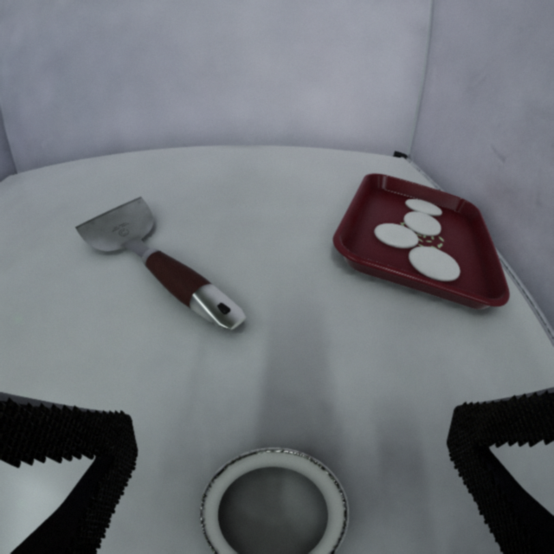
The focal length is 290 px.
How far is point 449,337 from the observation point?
197 mm

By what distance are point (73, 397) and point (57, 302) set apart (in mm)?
108

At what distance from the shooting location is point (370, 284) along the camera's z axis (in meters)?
0.242

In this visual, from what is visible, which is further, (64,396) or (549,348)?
(549,348)

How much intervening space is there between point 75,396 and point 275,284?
17.8 centimetres

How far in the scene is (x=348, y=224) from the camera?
27.9 cm

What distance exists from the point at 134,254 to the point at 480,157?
48.6 cm

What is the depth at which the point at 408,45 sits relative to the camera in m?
0.421

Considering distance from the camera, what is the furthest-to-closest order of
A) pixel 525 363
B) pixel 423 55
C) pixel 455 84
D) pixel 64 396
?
pixel 423 55, pixel 455 84, pixel 525 363, pixel 64 396

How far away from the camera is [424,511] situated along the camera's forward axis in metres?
0.104

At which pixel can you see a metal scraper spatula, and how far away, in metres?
[127, 216], 0.292 metres

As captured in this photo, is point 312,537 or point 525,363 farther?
point 525,363

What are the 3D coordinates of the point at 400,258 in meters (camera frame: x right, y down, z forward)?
(0.123, -0.018, 0.267)

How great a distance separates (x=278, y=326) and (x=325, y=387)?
0.057 meters

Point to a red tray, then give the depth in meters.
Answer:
(468,232), 0.320 meters

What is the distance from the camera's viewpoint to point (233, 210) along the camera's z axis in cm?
33.4

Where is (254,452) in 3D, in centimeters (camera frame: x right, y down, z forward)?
(-1.0, 7.5, 10.6)

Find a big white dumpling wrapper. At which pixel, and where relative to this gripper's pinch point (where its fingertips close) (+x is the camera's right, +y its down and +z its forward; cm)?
[444, 264], offset (16.3, -5.9, 18.8)

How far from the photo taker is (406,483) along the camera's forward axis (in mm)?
119

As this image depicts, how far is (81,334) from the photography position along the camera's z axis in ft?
0.616

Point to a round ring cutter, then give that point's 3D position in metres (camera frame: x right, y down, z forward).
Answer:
[281, 456], at (0.002, 0.081, 0.112)
